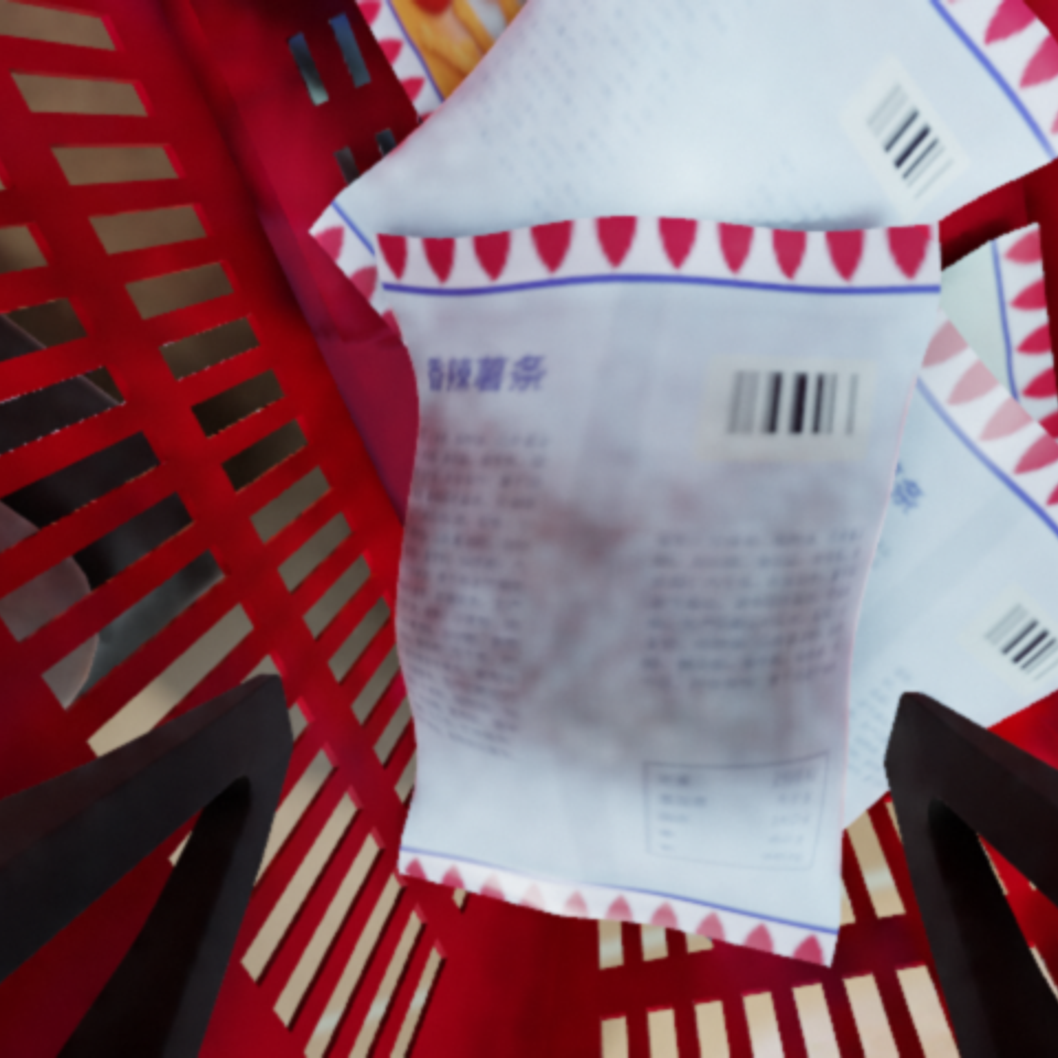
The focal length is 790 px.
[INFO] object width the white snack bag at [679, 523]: 0.09 m
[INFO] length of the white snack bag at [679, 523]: 0.15 m
